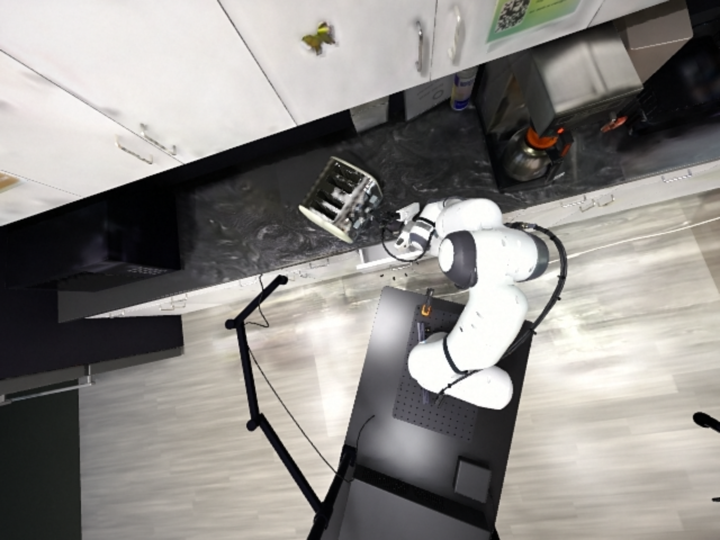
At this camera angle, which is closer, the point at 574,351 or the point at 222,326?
the point at 574,351

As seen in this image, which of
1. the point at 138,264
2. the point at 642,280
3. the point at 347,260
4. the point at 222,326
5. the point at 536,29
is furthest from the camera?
the point at 222,326

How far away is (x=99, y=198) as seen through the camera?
41.79 inches

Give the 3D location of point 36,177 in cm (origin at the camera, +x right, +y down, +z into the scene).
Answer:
(-96.7, -27.7, 78.8)

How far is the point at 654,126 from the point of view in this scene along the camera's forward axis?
0.975 m

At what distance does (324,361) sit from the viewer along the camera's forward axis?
1989 mm

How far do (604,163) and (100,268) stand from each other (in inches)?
81.72

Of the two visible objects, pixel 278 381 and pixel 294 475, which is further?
pixel 278 381

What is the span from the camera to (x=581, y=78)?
2.216 feet

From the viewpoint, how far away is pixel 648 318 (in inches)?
64.64

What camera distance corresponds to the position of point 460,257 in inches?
19.58

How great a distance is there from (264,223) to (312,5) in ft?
3.002

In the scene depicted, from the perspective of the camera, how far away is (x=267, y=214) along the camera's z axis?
1297 millimetres

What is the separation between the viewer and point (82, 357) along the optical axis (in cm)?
155.0

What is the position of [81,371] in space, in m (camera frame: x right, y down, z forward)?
(-1.612, 0.589, 1.526)

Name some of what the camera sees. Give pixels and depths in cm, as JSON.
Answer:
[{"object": "coffee maker", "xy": [512, 97], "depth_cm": 92.1}, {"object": "toaster", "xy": [327, 197], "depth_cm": 115.2}, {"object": "small dark grey box", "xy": [477, 477], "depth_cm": 94.3}, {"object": "steel coffee pot", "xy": [530, 150], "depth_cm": 95.2}]

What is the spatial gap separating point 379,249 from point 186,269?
994 millimetres

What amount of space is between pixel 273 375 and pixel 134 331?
3.350ft
